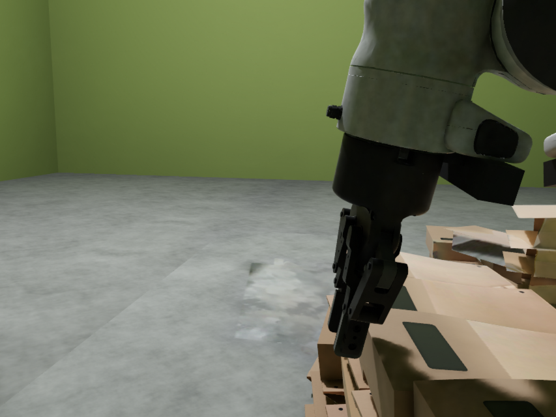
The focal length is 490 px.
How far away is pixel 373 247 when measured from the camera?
0.350 m

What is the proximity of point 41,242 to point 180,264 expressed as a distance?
2.298 ft

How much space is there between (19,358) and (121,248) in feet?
3.032

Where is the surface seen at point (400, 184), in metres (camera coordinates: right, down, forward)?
(0.084, -0.017, 0.341)

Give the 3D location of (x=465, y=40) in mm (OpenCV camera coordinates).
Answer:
(119, -107, 317)

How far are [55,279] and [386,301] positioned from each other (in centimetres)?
140.7

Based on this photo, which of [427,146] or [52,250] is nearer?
[427,146]

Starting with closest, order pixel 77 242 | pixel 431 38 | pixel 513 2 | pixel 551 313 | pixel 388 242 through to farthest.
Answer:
pixel 513 2 → pixel 431 38 → pixel 388 242 → pixel 551 313 → pixel 77 242

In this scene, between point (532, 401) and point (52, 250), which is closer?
point (532, 401)

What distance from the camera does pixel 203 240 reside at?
2.078 meters

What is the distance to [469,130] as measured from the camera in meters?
0.334

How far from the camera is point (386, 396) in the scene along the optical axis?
1.251 feet

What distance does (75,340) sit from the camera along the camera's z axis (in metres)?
1.090

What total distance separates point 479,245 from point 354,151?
1185 millimetres

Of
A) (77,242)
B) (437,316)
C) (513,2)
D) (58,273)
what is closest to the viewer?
(513,2)

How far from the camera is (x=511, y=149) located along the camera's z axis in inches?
13.46

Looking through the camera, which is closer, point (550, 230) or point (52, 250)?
point (550, 230)

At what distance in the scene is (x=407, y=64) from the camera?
31.6 cm

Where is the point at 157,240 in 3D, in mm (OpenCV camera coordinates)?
(-512, 134, 2061)

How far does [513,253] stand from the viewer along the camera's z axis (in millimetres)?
1029

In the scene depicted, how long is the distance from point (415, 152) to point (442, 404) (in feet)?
0.544

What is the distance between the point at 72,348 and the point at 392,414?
0.880 metres

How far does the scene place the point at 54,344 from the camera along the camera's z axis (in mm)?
1068
